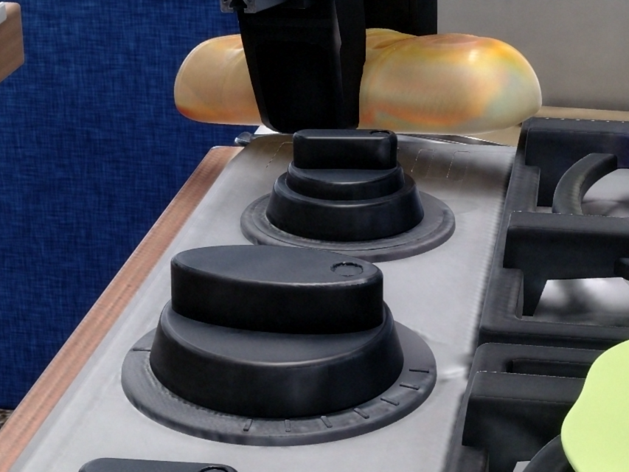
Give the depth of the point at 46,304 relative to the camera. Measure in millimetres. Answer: around 1366 millimeters
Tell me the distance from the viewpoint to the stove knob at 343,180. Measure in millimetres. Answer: around 372 millimeters
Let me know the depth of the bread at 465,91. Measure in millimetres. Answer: around 396 millimeters
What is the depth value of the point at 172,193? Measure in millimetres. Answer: around 1309 millimeters
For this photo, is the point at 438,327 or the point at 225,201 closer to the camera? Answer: the point at 438,327
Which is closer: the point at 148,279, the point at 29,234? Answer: the point at 148,279
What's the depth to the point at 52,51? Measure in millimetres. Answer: around 1284 millimeters
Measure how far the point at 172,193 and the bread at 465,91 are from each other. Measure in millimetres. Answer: around 924 millimeters
